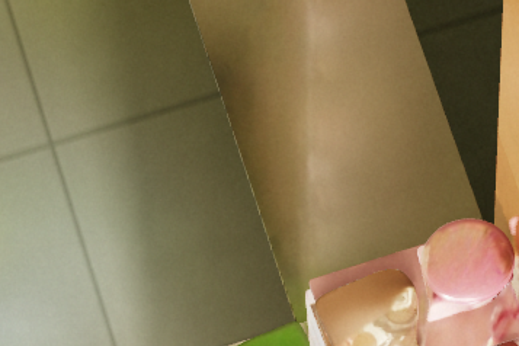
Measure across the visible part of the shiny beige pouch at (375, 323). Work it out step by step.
Physical size: about 12.1 cm
Opposite edges: (328, 339), (418, 309)
Size in the image = sqrt((418 - 328)^2 + (339 - 309)^2) = 95 px
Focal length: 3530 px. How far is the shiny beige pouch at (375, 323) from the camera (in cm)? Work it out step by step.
Depth = focal length * physical size / size in the image = 3530 * 12.1 / 95 = 449.6 cm
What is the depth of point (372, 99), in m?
4.953
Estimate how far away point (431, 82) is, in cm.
496.2
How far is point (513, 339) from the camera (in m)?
4.525
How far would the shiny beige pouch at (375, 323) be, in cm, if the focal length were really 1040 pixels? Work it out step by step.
Depth = focal length * physical size / size in the image = 1040 * 12.1 / 95 = 132.5 cm
